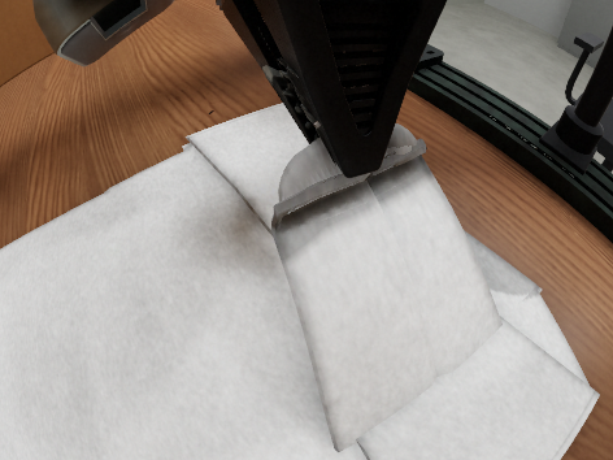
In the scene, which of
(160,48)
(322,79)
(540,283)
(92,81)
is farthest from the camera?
(160,48)

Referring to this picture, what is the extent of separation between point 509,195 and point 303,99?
0.589 feet

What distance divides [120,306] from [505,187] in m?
0.264

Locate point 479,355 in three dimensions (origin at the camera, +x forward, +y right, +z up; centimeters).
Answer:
(12.9, 8.1, -6.2)

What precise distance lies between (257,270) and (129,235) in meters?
0.091

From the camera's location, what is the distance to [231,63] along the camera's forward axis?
0.318m

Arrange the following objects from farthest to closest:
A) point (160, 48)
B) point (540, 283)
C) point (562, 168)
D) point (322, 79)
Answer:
point (160, 48)
point (562, 168)
point (540, 283)
point (322, 79)

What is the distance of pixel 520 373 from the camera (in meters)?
0.120

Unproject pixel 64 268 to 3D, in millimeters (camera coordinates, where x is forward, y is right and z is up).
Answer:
(171, -163, -29)

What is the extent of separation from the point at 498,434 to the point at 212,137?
0.256 metres

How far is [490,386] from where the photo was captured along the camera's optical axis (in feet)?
0.392

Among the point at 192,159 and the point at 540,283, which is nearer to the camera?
the point at 540,283

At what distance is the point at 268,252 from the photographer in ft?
0.571

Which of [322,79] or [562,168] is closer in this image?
[322,79]

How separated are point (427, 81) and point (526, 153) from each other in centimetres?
11.3

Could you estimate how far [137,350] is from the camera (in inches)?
5.66

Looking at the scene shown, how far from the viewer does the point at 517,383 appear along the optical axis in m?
0.117

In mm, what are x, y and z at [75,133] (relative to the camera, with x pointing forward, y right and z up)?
(266, -247, 93)

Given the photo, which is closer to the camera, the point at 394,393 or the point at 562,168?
the point at 394,393

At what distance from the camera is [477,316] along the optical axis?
129 mm

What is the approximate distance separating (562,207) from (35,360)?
1.231ft

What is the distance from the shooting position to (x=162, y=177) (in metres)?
0.212

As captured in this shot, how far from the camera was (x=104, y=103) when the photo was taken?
0.963ft
